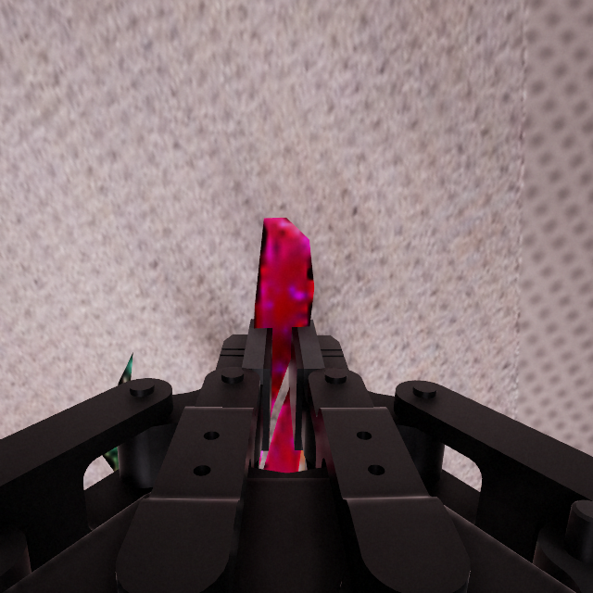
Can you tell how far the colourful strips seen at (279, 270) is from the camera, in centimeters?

about 14.1 centimeters

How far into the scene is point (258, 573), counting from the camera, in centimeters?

about 6.5 centimeters

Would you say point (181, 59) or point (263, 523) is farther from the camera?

point (181, 59)

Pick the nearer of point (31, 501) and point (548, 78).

point (31, 501)

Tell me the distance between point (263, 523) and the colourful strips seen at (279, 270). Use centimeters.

about 7.8 centimeters

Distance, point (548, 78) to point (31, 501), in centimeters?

about 20.1 centimeters

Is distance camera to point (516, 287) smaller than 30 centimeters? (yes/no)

yes

